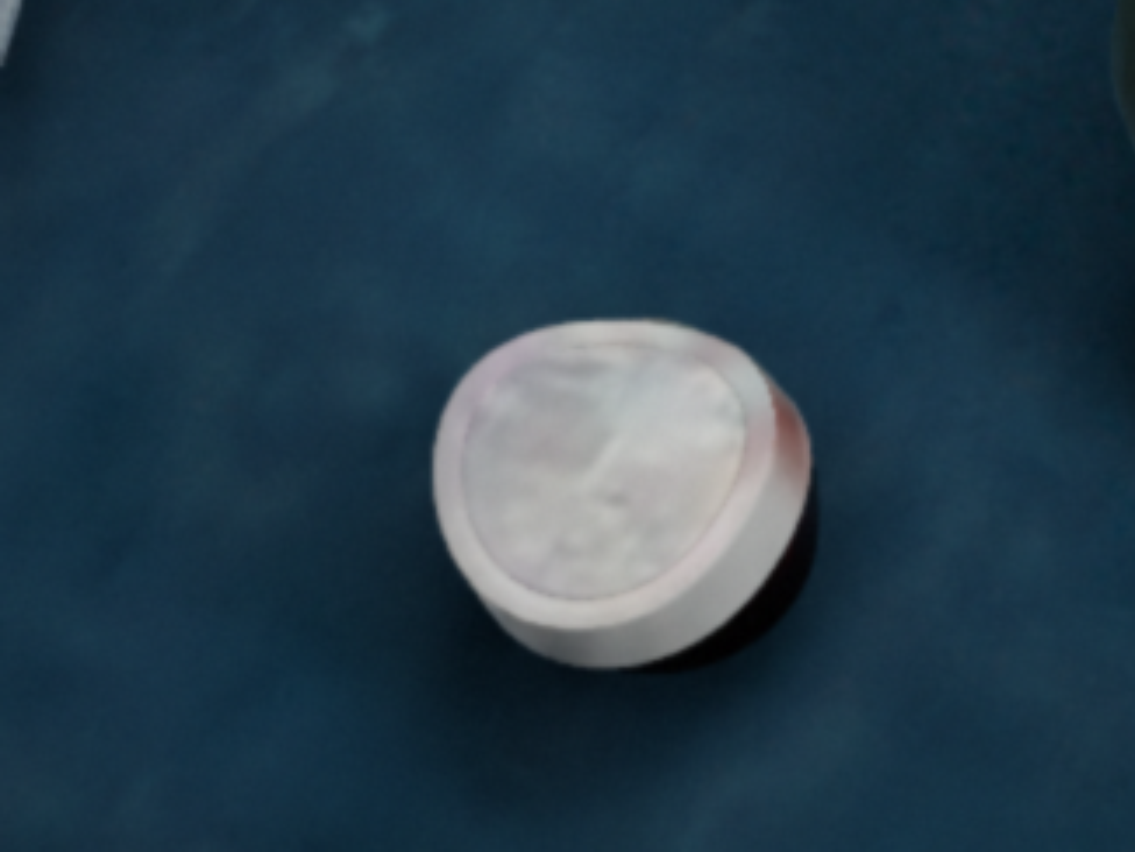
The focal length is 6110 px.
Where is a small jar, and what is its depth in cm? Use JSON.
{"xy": [637, 556], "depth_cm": 62.3}
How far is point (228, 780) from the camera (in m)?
0.657
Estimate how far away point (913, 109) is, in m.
0.682
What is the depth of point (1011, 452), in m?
0.655
